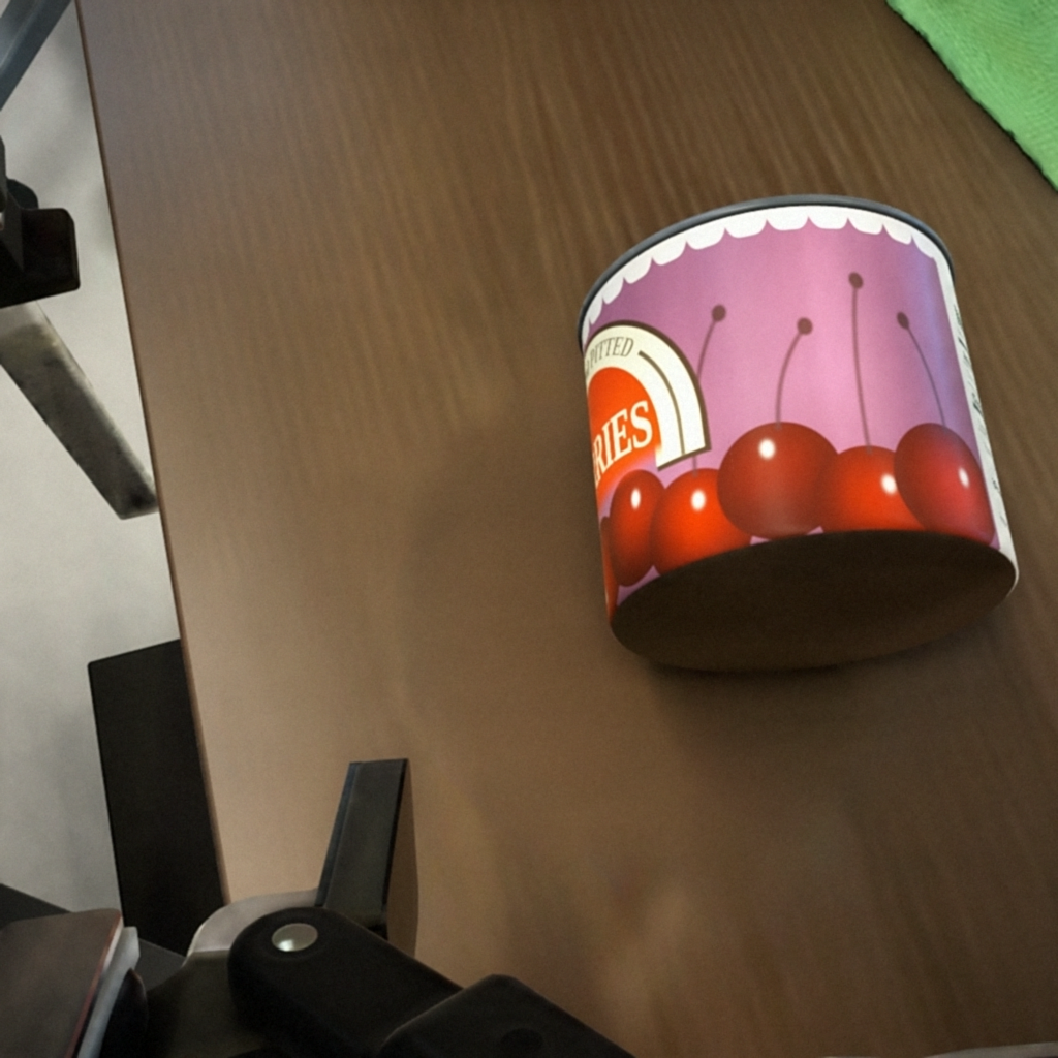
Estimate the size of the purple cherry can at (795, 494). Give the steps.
Physical size ≈ 7.9 cm
Opposite edges: (749, 213), (824, 665)
Size in the image = √((824 - 749)² + (665 - 213)²) = 458 px
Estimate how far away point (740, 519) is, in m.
0.171
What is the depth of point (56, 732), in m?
0.949
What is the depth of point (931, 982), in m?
0.202
